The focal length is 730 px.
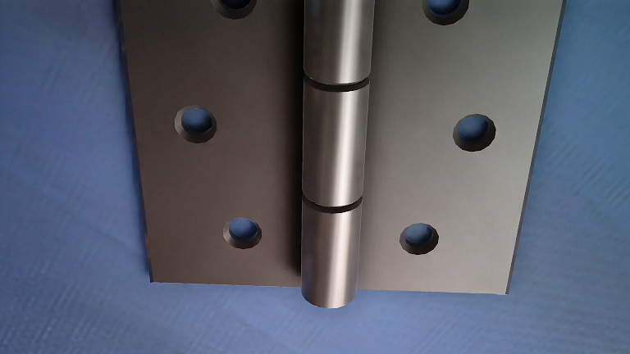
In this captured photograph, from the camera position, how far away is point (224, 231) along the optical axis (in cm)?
14.9

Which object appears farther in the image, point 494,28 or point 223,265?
point 223,265

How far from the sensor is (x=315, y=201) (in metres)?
0.135

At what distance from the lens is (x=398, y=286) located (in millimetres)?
155

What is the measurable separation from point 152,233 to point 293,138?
0.037 metres

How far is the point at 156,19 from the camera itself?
12.6 cm

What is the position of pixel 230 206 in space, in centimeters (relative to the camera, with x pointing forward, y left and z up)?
(14.6, 1.7, -0.6)

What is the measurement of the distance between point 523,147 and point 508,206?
1.3 centimetres

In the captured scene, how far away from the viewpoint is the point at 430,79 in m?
0.130

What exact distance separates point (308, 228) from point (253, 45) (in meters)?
0.036

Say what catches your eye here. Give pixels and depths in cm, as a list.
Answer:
- metal door hinge [346, 87]: 12.3 cm

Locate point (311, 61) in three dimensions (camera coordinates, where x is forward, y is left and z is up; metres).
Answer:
(0.122, 0.001, 0.019)

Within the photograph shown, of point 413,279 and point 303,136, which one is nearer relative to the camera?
point 303,136

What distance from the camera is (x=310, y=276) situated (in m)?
0.144

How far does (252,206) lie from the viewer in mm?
145

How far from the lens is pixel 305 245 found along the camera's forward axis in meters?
0.142

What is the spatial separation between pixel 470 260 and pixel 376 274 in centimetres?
2.0
